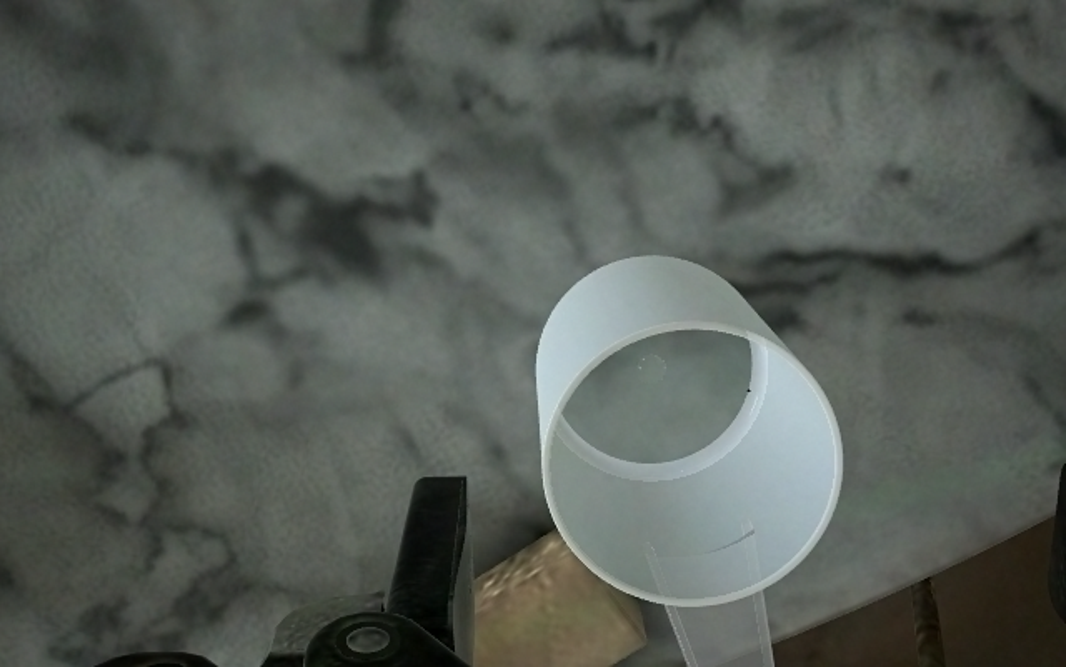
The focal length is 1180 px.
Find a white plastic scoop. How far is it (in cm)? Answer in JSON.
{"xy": [737, 486], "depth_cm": 21.8}
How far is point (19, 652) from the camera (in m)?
0.24
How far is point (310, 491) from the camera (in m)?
0.23
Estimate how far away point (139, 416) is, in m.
0.23
